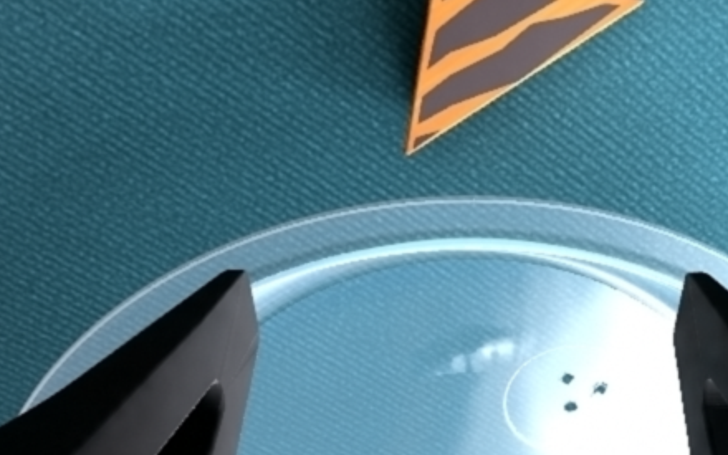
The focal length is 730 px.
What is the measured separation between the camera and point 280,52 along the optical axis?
174mm

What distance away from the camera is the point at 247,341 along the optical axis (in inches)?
4.44

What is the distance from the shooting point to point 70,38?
18.0cm

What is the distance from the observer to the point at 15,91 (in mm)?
188

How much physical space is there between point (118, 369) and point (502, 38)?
0.089 m

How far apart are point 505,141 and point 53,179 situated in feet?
0.358

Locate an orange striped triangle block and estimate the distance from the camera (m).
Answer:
(502,12), 0.136 m

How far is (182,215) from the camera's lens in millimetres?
199

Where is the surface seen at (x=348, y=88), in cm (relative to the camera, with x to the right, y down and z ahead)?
(-0.3, -3.3, 17.6)

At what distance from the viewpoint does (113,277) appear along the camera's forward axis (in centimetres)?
21.1

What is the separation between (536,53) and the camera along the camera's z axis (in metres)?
0.139

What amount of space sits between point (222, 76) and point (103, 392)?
111 millimetres

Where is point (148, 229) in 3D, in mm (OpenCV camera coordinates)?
(-51, -1, 203)

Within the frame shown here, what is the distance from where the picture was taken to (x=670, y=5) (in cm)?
15.5
